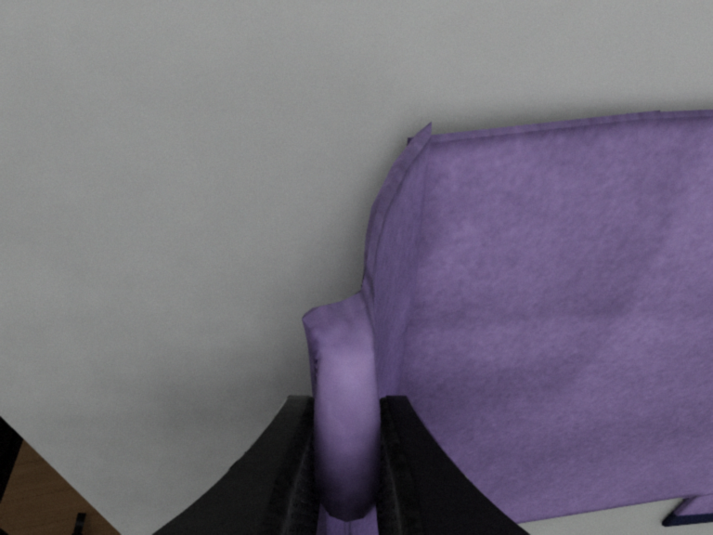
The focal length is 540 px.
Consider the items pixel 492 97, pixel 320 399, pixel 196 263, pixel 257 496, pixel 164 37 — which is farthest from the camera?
pixel 196 263

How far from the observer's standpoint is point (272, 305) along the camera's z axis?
198mm

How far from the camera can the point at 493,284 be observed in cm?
19.4

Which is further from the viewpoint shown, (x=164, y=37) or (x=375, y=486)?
(x=164, y=37)

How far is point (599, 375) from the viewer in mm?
252

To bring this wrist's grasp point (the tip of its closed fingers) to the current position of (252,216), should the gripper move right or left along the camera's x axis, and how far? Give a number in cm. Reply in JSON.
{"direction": "left", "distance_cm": 3.2}

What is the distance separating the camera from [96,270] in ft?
0.578

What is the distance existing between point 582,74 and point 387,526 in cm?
13.4

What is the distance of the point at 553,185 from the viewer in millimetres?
170

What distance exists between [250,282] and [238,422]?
0.085 m

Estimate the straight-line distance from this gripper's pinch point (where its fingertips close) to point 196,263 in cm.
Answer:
9.2

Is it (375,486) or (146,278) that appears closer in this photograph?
(375,486)

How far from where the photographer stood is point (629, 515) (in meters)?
0.386

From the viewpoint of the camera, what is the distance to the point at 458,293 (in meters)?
0.192

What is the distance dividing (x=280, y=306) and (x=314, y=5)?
0.344 ft

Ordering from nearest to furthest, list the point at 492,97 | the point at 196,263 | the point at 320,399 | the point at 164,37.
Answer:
the point at 320,399
the point at 164,37
the point at 492,97
the point at 196,263

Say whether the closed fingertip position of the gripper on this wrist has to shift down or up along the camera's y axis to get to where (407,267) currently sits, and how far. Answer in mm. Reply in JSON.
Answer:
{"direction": "up", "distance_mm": 37}

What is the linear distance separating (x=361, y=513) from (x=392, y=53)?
0.113m

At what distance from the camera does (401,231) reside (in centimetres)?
14.3

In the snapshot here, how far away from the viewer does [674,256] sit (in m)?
0.205

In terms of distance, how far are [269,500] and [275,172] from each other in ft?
0.358

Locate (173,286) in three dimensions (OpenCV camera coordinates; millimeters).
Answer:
(-64, 7, 185)

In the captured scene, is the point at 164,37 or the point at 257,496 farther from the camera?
the point at 164,37

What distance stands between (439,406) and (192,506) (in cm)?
18.4

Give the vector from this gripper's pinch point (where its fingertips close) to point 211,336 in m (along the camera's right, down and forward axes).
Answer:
(-0.054, -0.010, 0.090)

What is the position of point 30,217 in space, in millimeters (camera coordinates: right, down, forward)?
(-98, -15, 160)

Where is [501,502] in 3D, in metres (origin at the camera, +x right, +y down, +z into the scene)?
(0.089, 0.145, 0.329)
